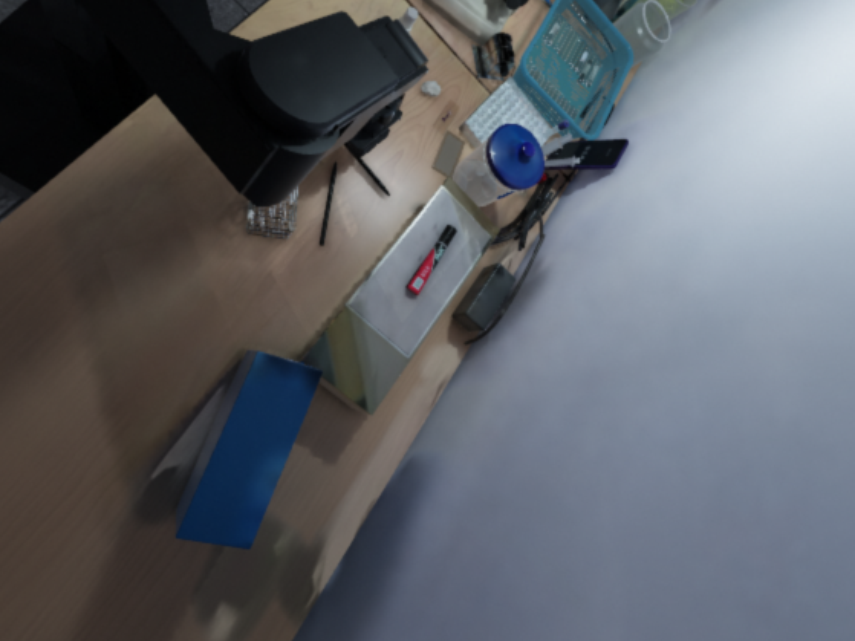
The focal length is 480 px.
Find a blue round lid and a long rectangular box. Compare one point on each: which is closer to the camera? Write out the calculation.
Blue round lid: at (508, 152), depth ≈ 78.5 cm
Long rectangular box: at (357, 370), depth ≈ 70.1 cm
Compare the depths: 70.1 < 78.5
Closer to the camera: long rectangular box
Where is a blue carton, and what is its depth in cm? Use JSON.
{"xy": [256, 406], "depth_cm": 58.8}
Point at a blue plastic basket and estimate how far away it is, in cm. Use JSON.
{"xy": [607, 29], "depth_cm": 108.2}
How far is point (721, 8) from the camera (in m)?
1.057
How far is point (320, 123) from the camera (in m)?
0.371
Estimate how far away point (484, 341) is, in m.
0.860
